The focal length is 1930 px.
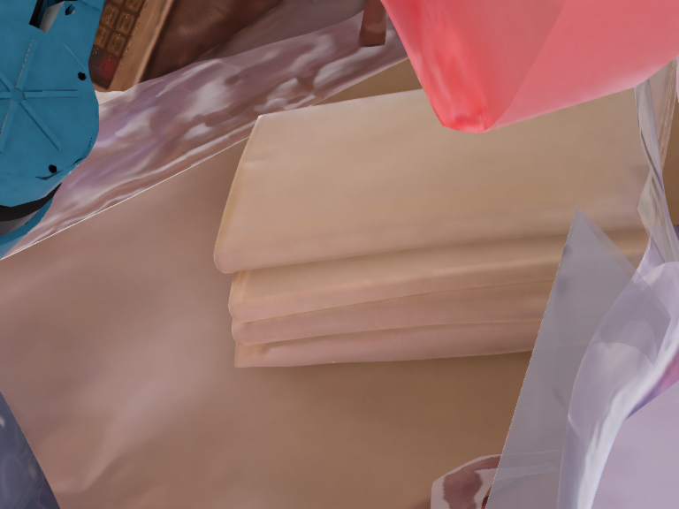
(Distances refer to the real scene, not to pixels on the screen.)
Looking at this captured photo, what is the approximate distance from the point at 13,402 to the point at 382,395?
226mm

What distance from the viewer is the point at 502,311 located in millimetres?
1017

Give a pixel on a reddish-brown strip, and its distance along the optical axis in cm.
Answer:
(377, 33), 129.6 cm

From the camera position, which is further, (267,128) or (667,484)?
(267,128)

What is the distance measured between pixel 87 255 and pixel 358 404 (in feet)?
0.780

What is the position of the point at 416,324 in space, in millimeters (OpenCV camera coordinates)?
(42, 38, 1043)

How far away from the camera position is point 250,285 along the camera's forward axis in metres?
1.071

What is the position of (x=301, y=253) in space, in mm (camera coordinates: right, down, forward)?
(-21, -1, 1057)

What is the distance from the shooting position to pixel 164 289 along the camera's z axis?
1163 mm

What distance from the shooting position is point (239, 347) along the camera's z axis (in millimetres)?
1107

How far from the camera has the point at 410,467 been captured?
3.291 feet

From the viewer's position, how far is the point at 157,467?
1.064 meters

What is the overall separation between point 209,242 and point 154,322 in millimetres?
69

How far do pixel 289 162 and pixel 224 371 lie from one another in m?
0.125

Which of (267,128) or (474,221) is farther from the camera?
(267,128)

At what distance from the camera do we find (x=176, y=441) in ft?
3.518

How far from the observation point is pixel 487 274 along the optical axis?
1006 mm

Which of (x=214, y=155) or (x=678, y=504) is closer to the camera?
(x=678, y=504)
